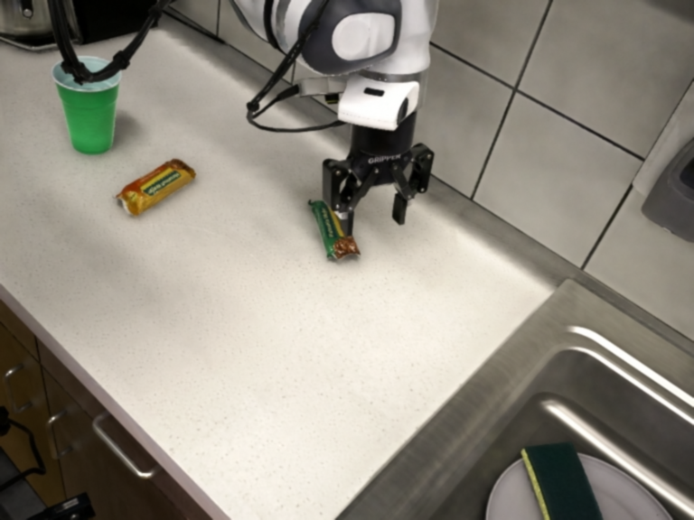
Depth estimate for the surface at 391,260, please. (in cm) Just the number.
96.2
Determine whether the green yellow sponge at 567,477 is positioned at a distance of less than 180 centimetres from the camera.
yes
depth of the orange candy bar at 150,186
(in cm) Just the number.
93.9
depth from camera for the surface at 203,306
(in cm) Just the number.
83.7
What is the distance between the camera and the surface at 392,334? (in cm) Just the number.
86.3
